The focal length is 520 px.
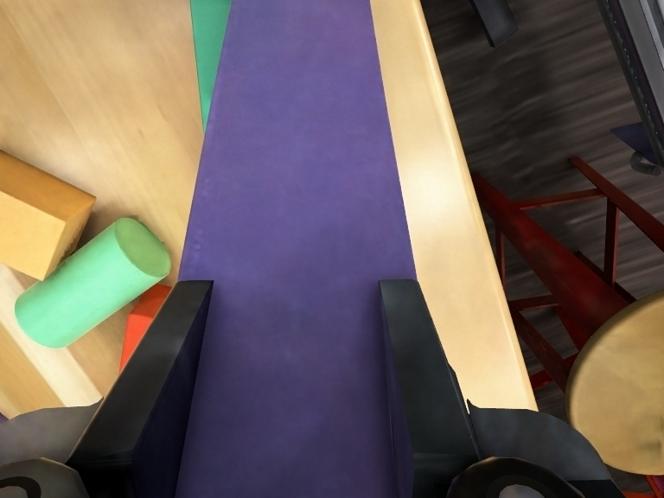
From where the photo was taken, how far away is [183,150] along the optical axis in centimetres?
27.2

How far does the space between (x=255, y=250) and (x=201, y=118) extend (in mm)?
201

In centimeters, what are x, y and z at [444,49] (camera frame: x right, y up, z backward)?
(26.6, 47.0, -122.6)

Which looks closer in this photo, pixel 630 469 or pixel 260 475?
pixel 260 475

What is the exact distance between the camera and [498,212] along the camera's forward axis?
113.9cm

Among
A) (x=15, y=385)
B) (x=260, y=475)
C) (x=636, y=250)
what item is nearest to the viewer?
(x=260, y=475)

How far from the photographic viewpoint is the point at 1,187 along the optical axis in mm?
245

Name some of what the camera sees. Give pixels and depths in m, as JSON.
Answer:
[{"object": "stool", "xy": [619, 369], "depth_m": 0.749}, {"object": "short green cylinder", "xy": [67, 296], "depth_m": 0.264}]

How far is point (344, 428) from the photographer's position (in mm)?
66

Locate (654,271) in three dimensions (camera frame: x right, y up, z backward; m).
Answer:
(0.908, -0.062, -1.461)

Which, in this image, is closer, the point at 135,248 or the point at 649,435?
the point at 135,248

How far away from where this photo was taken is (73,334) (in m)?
0.278

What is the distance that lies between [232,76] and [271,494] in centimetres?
8.9

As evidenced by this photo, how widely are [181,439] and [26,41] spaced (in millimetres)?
257

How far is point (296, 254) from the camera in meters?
0.084

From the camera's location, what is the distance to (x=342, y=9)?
0.136m

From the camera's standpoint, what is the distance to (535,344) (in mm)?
1051

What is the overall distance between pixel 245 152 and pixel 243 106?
0.015m
